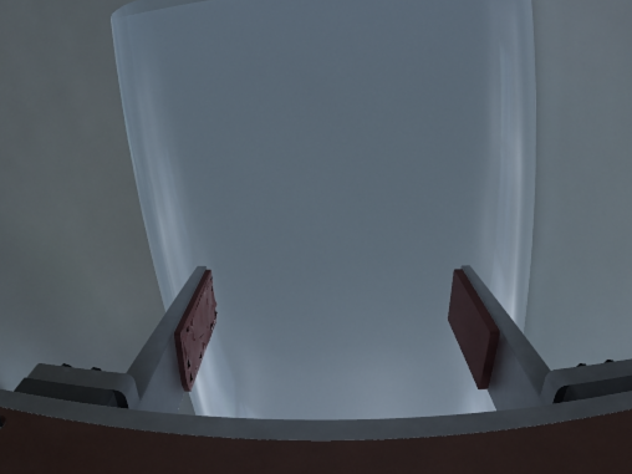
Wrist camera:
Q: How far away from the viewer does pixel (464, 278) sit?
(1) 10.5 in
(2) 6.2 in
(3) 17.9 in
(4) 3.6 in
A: 2
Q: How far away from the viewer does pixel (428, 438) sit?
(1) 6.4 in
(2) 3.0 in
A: 2
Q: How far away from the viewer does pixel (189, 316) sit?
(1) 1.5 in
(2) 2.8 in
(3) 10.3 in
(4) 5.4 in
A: 4
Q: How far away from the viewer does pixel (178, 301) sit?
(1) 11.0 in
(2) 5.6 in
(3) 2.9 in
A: 2
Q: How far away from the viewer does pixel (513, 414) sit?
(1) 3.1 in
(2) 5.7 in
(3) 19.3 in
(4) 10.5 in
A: 1
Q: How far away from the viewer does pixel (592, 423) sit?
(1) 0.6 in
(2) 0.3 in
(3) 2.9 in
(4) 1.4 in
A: 3
